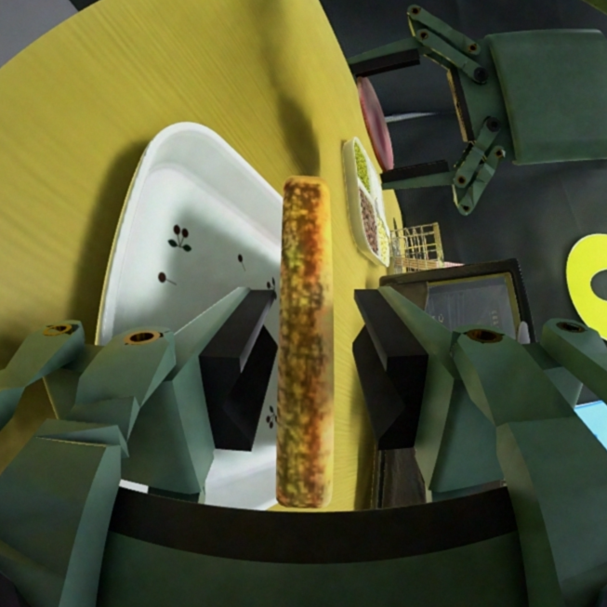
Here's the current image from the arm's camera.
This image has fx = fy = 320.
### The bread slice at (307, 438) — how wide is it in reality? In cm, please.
It measures about 1.5 cm.

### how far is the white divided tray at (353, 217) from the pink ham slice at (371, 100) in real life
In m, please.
I get 0.157 m.

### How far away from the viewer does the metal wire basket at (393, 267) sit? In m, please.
0.545 m from the camera.

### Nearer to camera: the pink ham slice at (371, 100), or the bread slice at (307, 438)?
Looks like the bread slice.

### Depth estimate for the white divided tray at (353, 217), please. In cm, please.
I'd estimate 36.4 cm.

